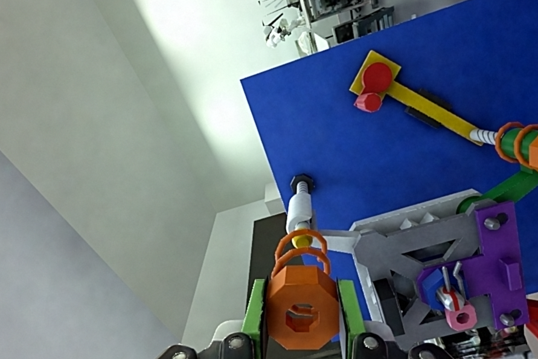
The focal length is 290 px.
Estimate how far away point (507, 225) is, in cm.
25.0
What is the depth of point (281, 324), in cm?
14.0
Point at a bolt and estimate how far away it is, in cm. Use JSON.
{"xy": [455, 303], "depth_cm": 24.1}
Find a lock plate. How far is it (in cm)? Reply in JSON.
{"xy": [503, 274], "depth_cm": 25.7}
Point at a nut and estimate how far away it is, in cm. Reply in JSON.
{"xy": [435, 304], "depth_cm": 25.8}
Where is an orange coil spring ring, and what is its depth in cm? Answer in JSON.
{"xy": [308, 334], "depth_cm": 14.1}
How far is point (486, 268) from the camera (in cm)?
26.1
